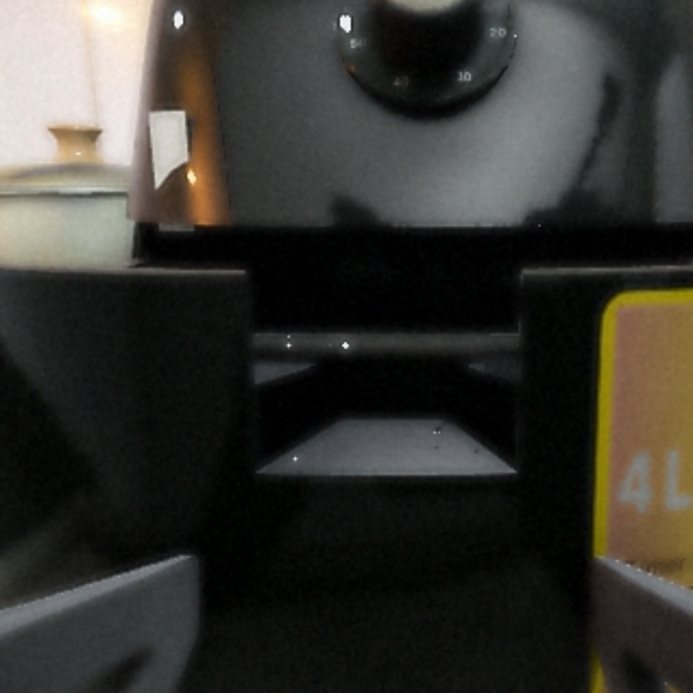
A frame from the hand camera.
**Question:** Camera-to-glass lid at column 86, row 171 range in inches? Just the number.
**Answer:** 15.3

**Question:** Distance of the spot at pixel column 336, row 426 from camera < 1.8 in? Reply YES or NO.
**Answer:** NO

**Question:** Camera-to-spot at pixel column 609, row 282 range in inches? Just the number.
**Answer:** 3.1

